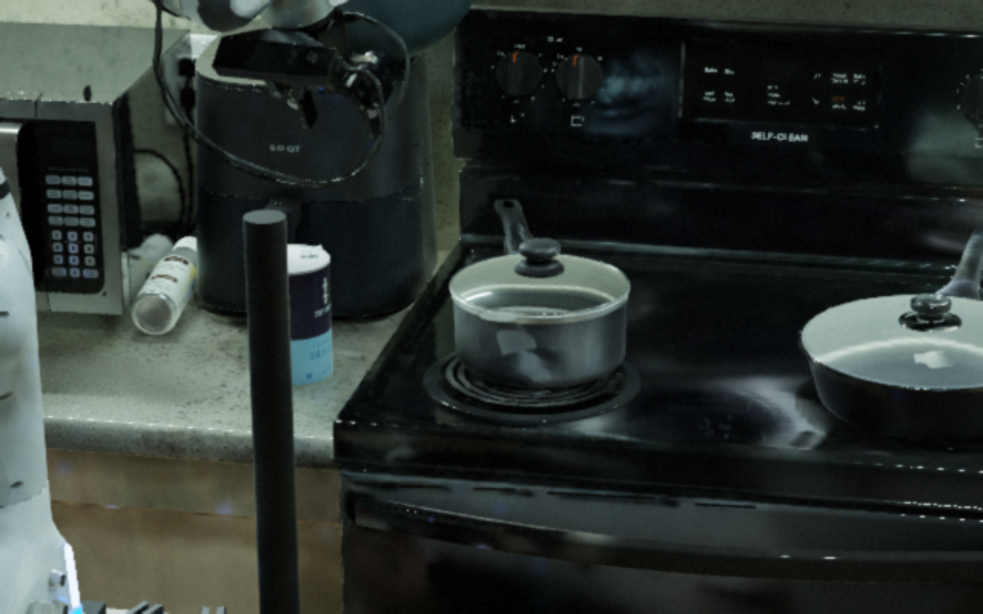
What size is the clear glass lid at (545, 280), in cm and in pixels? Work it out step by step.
Actual size ~ 18.8 cm
Endpoints: (451, 280), (628, 280)
Size in pixels = 628 - 451 = 177 px
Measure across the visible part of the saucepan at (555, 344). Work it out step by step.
Actual size ~ 17.8 cm
Endpoints: (456, 344), (625, 344)
Size in pixels = 625 - 456 = 169 px
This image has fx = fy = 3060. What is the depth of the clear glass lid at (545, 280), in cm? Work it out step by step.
Distance = focal length * actual size / size in pixels = 3060 * 18.8 / 177 = 325.0 cm
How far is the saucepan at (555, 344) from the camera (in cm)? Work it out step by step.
Distance = focal length * actual size / size in pixels = 3060 * 17.8 / 169 = 322.3 cm
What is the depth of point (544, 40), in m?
3.55
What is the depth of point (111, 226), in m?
3.50
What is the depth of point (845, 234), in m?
3.55
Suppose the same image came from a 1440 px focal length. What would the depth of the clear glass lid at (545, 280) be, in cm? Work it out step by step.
Distance = focal length * actual size / size in pixels = 1440 * 18.8 / 177 = 152.9 cm
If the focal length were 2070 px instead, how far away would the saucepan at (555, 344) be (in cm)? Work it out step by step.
Distance = focal length * actual size / size in pixels = 2070 * 17.8 / 169 = 218.0 cm
